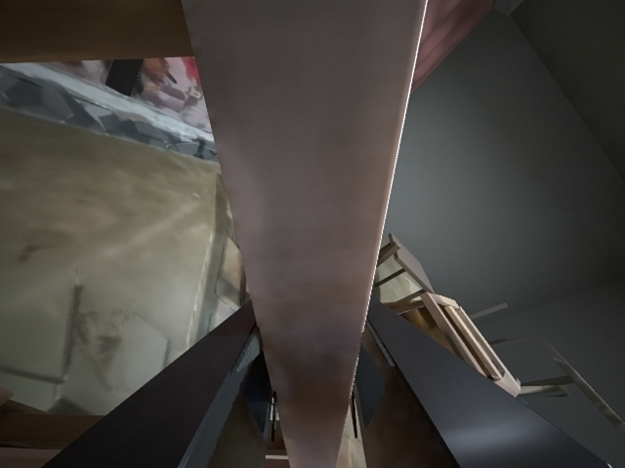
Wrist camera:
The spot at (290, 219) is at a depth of three centimetres.
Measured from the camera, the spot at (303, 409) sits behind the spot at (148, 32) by four centimetres.
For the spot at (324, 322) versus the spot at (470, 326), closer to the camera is the spot at (324, 322).
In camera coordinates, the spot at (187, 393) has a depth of three centimetres.
